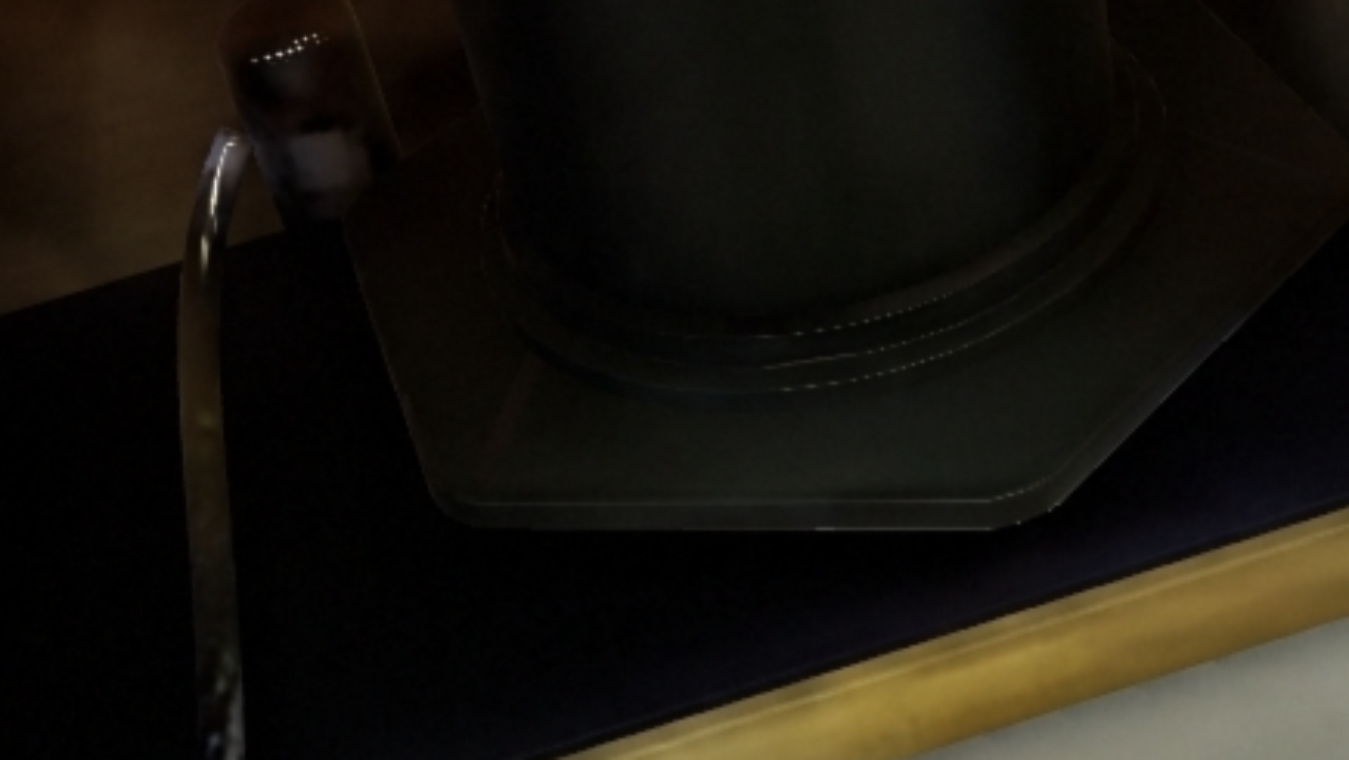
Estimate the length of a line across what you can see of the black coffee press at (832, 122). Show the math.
Actual size ≈ 9.8 cm
Endpoints: (453, 122), (1323, 122)
Size in pixels = 1323 − 453 = 870 px
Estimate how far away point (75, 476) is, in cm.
27.7
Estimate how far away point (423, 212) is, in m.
0.262
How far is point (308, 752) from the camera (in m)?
0.235
